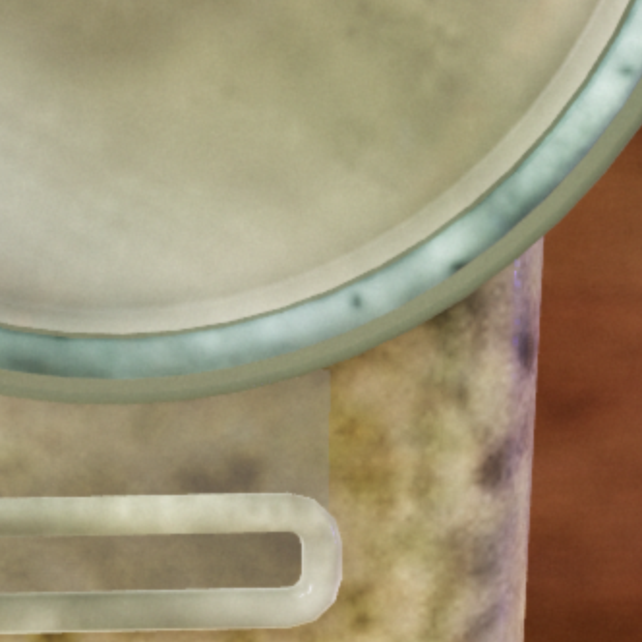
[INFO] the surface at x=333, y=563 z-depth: 18 cm
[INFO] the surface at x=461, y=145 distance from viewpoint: 18 cm
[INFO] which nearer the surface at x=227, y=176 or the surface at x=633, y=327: the surface at x=227, y=176
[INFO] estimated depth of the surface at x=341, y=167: 18 cm
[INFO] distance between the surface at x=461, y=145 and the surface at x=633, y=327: 93 cm
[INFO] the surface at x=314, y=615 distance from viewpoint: 18 cm
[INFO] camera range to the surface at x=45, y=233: 18 cm
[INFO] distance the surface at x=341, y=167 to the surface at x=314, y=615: 5 cm
